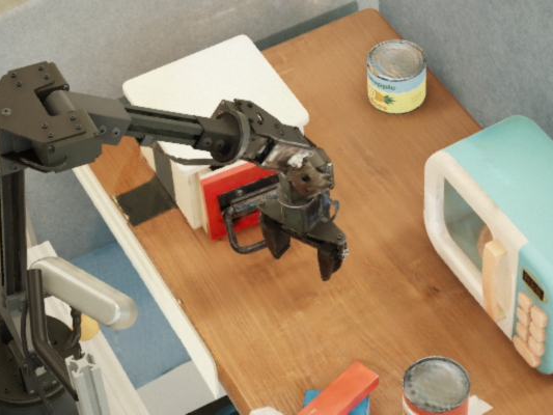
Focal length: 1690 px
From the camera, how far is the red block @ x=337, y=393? 1.56 metres
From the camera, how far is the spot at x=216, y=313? 1.68 metres
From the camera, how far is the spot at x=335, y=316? 1.67 metres
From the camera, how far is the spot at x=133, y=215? 1.77 metres
